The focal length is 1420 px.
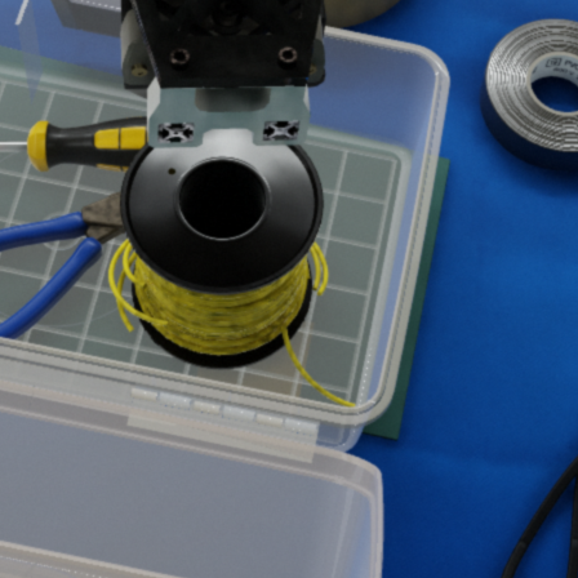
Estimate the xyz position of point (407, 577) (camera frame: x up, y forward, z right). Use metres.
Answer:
(-0.120, 0.599, 0.049)

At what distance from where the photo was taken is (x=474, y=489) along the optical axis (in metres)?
0.61

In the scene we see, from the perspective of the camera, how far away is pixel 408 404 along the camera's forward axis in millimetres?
630

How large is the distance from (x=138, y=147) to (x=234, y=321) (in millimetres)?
102

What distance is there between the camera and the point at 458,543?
23.84 inches

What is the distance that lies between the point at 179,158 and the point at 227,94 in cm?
17.9

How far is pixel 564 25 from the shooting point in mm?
693

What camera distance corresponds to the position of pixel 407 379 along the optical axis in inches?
24.88

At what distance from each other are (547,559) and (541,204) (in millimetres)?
169

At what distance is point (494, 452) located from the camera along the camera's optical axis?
0.62 metres

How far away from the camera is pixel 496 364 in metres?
0.64

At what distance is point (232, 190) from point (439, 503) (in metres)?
0.16

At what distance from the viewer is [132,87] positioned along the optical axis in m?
0.42

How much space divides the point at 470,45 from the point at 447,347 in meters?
0.17

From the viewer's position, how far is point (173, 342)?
0.63 m

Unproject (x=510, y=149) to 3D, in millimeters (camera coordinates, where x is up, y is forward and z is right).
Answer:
(67, 680, 107)

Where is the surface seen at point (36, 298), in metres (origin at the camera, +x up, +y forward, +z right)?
(-0.004, 0.625, -0.110)
